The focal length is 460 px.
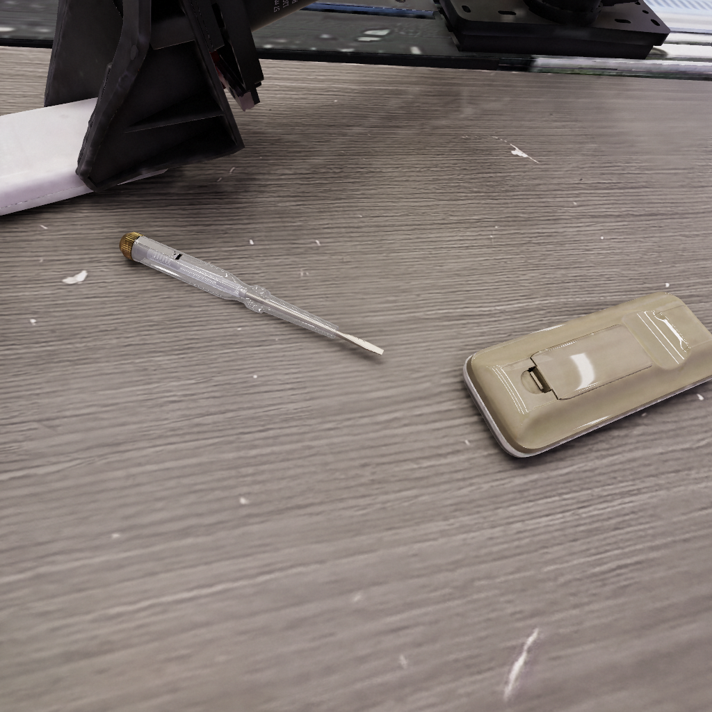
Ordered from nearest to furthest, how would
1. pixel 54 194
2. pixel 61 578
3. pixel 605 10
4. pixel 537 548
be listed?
pixel 61 578 → pixel 537 548 → pixel 54 194 → pixel 605 10

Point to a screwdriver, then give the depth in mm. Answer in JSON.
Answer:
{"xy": [135, 240], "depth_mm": 211}

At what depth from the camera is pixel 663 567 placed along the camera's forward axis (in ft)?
0.60

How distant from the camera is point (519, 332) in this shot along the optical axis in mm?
233

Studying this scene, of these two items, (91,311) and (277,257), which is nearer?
(91,311)

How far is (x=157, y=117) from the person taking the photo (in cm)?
21.4

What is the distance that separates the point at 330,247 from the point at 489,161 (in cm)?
13.6

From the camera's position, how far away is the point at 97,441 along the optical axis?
17.7 centimetres

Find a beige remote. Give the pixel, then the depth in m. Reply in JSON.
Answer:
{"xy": [513, 416], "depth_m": 0.186}

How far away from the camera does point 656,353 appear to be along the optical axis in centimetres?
21.3

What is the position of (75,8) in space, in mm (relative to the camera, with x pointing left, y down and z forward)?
(133, -164, 216)

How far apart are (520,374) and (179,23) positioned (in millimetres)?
193

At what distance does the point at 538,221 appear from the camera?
279mm

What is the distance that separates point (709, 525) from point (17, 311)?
31.3 cm

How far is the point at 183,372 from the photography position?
196mm

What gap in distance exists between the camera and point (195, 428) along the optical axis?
185 mm

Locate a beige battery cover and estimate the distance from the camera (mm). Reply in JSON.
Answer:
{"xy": [565, 377], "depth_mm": 194}

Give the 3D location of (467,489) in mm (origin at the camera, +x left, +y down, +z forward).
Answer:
(-46, 55, 189)

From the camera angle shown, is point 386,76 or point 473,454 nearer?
point 473,454

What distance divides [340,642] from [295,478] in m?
0.06
